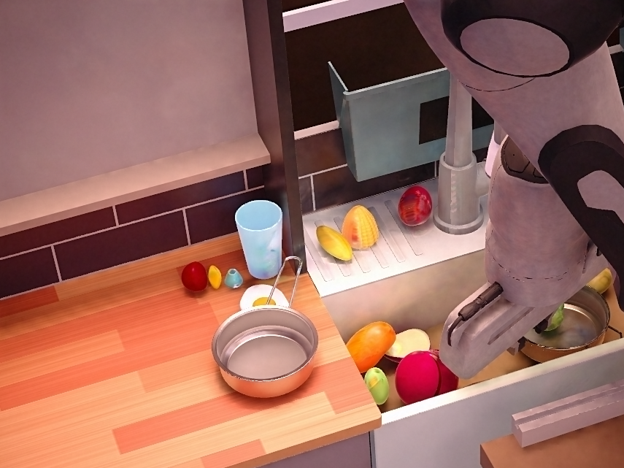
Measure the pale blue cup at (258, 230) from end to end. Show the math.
Real span: about 7.5 cm
Opposite edges: (258, 200), (258, 278)
Span in the image = 278 - 200 = 78 px
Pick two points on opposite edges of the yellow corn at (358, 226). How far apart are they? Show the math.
Real span: about 3.9 cm
Opposite edges: (348, 213), (372, 245)
Span in the image = sqrt((372 - 348)^2 + (245 - 213)^2) = 40 px
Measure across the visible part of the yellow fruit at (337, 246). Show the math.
Real span: about 4.6 cm
Opposite edges: (318, 227), (350, 259)
Span in the image = sqrt((350 - 318)^2 + (259 - 227)^2) = 45 px
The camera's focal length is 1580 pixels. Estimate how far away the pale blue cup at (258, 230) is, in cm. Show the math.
Distance from the camera = focal length * real span / span in the image = 1580 * 7.5 / 78 = 151.9 cm
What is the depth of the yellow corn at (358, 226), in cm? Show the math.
Distance from the camera = focal length * real span / span in the image = 1580 * 3.9 / 40 = 154.1 cm
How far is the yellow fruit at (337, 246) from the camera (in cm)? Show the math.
Distance from the camera = focal length * real span / span in the image = 1580 * 4.6 / 45 = 161.5 cm
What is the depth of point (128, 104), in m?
1.406
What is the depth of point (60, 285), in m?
1.508
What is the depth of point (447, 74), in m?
1.458
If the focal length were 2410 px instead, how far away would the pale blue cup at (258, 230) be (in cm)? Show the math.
Distance from the camera = focal length * real span / span in the image = 2410 * 7.5 / 78 = 231.7 cm
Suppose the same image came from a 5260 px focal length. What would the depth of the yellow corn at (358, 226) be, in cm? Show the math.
Distance from the camera = focal length * real span / span in the image = 5260 * 3.9 / 40 = 512.9 cm
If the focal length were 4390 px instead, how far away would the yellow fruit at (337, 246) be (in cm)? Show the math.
Distance from the camera = focal length * real span / span in the image = 4390 * 4.6 / 45 = 448.8 cm
